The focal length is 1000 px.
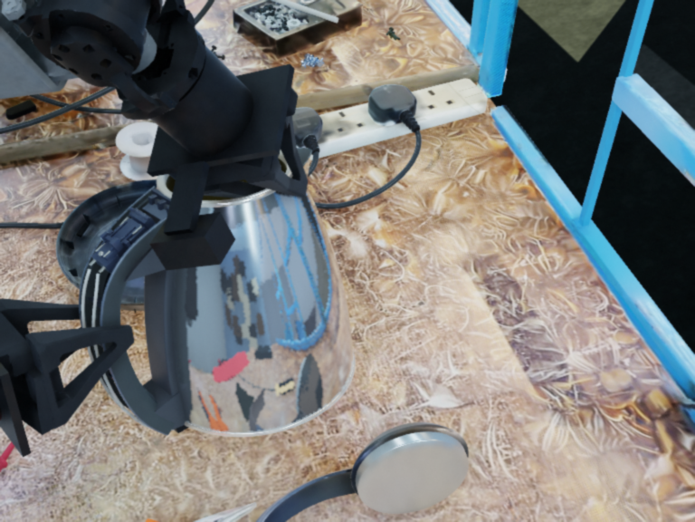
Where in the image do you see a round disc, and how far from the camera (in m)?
[428, 468], 0.751 m

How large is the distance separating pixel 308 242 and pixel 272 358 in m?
0.088

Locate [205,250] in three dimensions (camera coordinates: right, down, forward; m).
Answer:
(-0.086, -0.006, 0.605)

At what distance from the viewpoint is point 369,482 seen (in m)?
0.746

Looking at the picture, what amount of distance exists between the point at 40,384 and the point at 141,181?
1.311ft

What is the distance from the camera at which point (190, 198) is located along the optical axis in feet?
2.014

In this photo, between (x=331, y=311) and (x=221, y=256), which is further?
(x=331, y=311)

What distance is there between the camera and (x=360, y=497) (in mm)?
758

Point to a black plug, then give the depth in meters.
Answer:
(398, 111), 1.067 meters

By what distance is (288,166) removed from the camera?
0.730 metres

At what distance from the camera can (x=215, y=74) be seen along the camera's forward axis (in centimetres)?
61.0

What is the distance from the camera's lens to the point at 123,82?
0.557m

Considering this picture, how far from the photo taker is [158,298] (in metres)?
0.723

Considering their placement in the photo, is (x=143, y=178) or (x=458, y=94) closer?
(x=143, y=178)

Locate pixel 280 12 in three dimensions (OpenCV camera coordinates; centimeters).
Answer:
(-8.3, -30.8, 123.5)

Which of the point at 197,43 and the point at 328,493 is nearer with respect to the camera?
the point at 197,43

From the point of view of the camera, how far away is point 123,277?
0.684 meters

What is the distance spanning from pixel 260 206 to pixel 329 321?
0.367 ft

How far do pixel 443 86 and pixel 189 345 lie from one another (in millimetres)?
534
